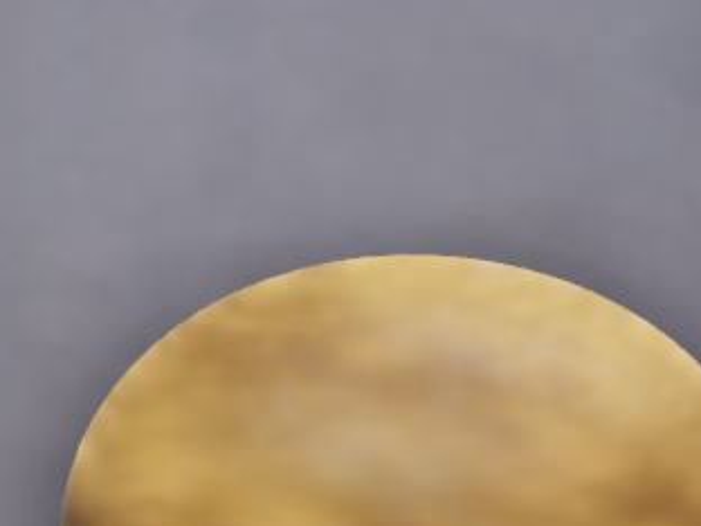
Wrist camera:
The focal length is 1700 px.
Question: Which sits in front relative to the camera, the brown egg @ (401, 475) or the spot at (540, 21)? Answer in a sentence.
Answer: Of the spot at (540, 21) and the brown egg @ (401, 475), the one nearer the lens is the brown egg @ (401, 475).

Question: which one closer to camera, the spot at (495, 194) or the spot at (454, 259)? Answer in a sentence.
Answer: From the camera's viewpoint, the closer of the spot at (495, 194) and the spot at (454, 259) is the spot at (454, 259).

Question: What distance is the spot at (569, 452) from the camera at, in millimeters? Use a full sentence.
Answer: The distance between the camera and the spot at (569, 452) comes out to 121 millimeters.

